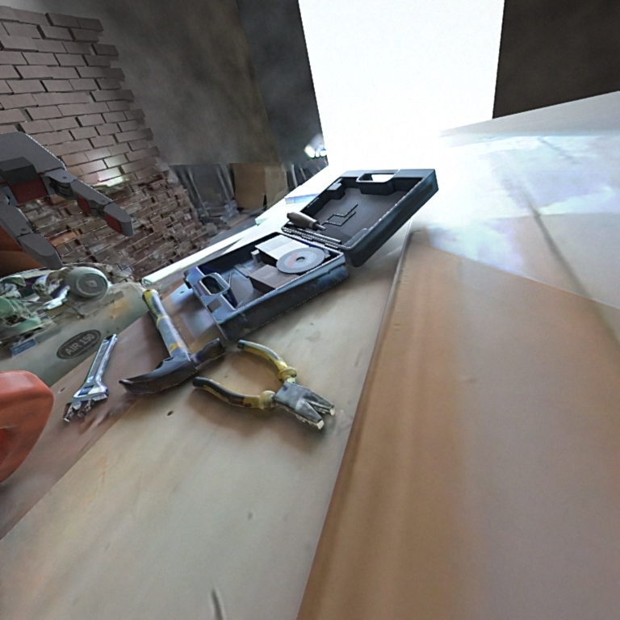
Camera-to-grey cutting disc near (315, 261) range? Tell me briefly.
I'd say 48.0 centimetres.
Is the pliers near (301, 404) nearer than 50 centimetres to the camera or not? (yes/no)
yes
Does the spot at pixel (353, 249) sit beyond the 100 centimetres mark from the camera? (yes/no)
no
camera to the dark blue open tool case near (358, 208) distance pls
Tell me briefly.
Roughly 60.3 centimetres.
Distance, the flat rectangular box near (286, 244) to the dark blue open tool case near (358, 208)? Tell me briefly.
roughly 17.6 centimetres
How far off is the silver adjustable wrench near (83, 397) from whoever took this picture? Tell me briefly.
Close to 37.6 centimetres.
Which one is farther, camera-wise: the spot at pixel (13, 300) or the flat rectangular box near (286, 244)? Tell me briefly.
The spot at pixel (13, 300) is the more distant one.
